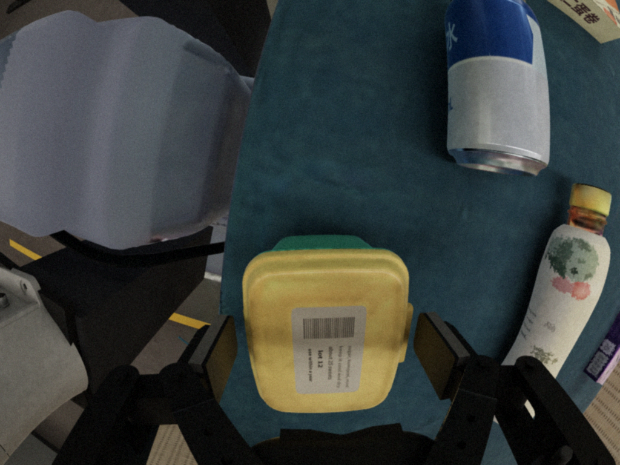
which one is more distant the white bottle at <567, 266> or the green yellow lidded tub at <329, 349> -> the white bottle
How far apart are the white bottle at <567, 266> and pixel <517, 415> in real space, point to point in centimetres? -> approximately 13.9 cm
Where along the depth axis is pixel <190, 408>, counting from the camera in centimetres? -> approximately 5.3 cm
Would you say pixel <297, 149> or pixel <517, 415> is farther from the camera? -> pixel <297, 149>
